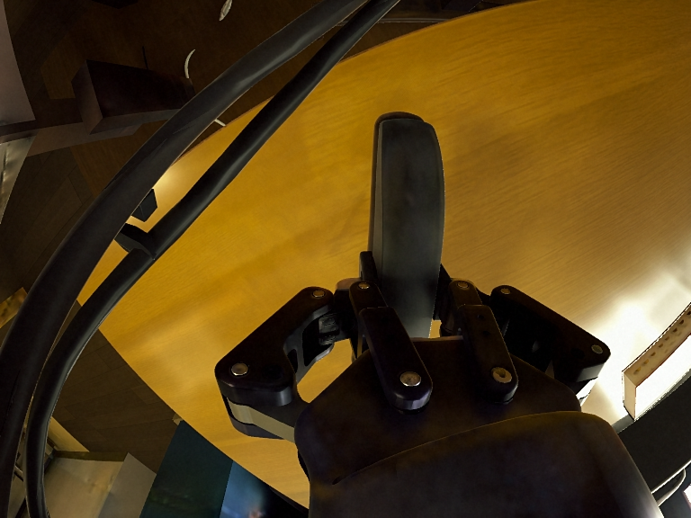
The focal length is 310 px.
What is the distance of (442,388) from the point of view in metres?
0.079

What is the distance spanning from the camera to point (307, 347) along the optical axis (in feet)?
0.411

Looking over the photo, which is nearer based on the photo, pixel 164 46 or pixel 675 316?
pixel 675 316

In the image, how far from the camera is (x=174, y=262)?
266 mm

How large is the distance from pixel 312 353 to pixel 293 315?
0.024 m

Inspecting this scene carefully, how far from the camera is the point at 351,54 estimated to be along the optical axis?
2.652 feet

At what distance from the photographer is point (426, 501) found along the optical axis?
0.033m

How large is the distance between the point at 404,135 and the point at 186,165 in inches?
7.39

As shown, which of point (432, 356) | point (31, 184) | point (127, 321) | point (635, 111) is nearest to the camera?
point (432, 356)

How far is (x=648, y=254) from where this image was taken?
266 millimetres

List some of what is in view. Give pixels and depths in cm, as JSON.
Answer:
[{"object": "black stapler", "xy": [403, 209], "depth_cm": 12.6}]

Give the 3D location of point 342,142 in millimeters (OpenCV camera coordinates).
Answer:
(-2, -88, 225)

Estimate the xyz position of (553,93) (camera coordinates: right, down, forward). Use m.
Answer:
(0.179, -0.142, 0.201)

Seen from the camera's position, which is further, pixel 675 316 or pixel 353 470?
pixel 675 316

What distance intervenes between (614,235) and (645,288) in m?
0.135

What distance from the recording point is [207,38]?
2.516 feet

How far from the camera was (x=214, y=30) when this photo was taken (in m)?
0.757

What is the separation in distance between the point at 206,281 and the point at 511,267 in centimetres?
28.9
